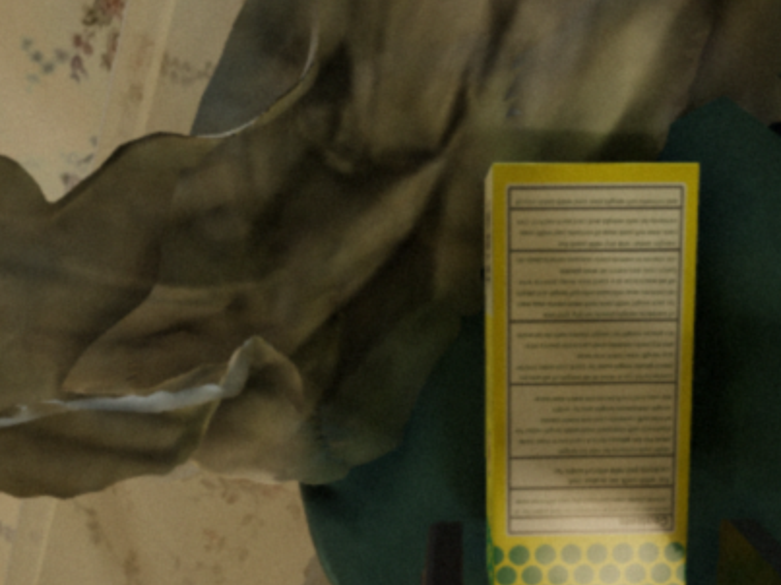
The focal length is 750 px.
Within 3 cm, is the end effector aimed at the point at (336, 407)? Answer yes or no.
no
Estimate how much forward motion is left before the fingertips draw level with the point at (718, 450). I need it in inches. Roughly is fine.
Something like 1 in.
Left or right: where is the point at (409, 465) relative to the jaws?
Left, no doubt.
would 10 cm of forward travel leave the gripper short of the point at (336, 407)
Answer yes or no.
no
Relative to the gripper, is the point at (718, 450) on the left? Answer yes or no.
no
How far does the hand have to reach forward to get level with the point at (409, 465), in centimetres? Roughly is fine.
About 6 cm along the axis.
